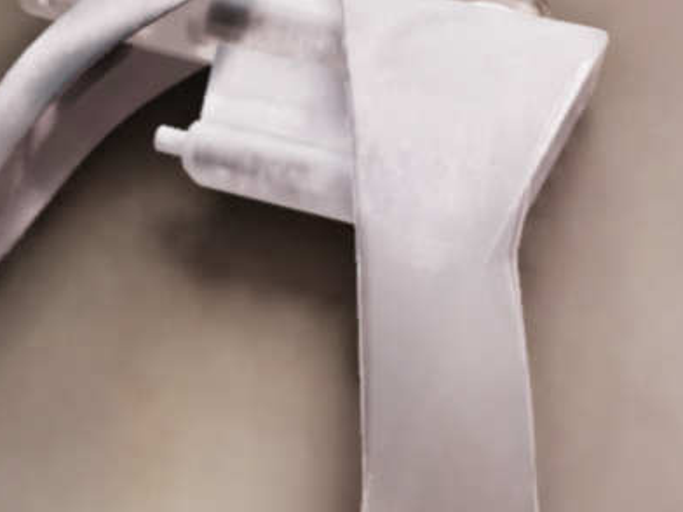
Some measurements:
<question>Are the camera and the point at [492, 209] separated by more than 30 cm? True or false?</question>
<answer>False.</answer>
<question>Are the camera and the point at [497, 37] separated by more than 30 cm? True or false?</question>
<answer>False.</answer>
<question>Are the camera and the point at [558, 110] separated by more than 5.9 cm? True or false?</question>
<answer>True.</answer>
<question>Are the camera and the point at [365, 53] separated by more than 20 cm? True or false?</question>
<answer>False.</answer>
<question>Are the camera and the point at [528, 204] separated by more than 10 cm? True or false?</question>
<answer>True.</answer>
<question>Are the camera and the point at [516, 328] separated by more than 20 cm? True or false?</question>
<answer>False.</answer>
